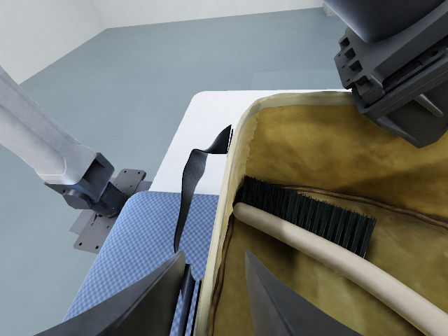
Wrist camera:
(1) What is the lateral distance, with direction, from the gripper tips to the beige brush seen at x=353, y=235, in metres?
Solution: Right 0.129 m
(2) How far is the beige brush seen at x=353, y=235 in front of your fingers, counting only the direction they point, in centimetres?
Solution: 4.4 cm
